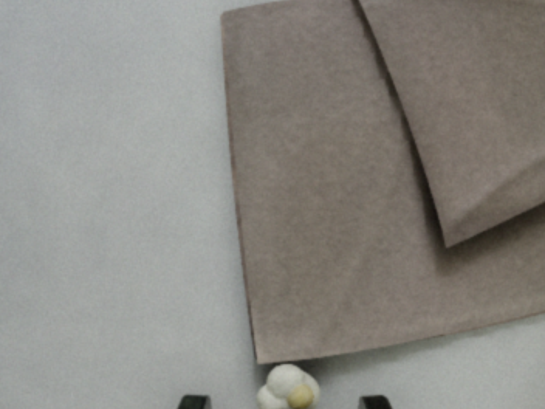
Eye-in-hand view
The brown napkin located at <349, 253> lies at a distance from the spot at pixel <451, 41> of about 0.069 m.
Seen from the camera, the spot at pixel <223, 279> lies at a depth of 0.113 m.
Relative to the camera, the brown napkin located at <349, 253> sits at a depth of 0.108 m.
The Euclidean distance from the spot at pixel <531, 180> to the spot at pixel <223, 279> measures 0.098 m.
